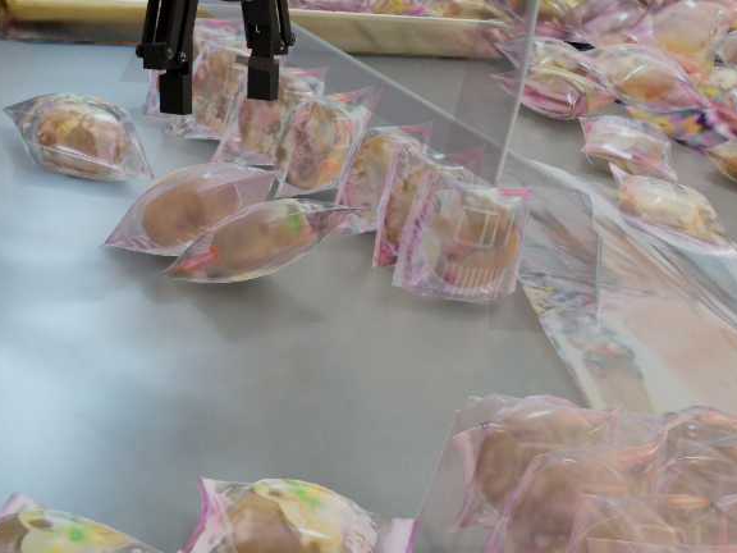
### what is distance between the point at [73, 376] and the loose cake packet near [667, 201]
Close to 21.1 inches.

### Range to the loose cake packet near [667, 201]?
I'd estimate 52.7 inches.

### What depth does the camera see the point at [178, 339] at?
Around 39.0 inches.

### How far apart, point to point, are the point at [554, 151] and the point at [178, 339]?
I'd say 21.9 inches.

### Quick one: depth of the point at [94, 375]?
The depth is 36.5 inches.

